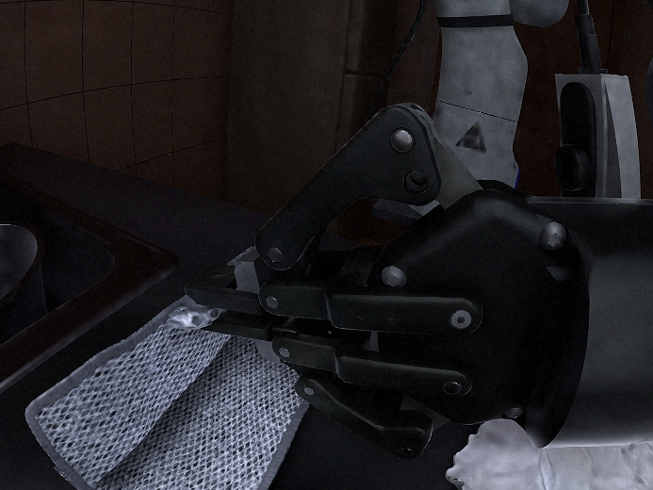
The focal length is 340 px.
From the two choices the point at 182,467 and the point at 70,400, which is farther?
the point at 182,467

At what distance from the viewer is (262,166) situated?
1.47 m

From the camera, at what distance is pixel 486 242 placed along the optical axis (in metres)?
0.08

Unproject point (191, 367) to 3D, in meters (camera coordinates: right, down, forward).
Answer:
(-0.060, 0.056, 0.141)

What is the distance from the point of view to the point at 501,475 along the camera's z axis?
0.14m

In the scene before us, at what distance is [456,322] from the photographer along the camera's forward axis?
0.267 ft

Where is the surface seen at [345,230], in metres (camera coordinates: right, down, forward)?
(0.089, -0.068, 1.618)

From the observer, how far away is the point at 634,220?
0.06 metres

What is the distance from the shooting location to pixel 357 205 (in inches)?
67.05

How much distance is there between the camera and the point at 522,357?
0.278ft

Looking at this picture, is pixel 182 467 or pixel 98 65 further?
pixel 98 65

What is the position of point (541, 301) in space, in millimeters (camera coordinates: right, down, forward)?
(55, 14, 76)

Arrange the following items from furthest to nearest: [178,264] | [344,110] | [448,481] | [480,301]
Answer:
[344,110] → [178,264] → [448,481] → [480,301]

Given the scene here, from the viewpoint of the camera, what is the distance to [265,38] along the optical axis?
120.4 centimetres

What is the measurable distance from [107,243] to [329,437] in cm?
26.0

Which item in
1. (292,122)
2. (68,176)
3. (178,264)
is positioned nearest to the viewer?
(178,264)

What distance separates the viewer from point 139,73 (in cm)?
94.1

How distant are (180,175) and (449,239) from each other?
1410mm

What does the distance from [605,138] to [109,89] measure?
1.18m

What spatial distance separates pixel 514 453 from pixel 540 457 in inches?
0.68

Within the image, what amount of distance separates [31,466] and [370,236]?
2037 mm

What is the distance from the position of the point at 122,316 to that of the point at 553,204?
0.801 feet

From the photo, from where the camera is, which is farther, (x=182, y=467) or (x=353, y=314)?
(x=182, y=467)
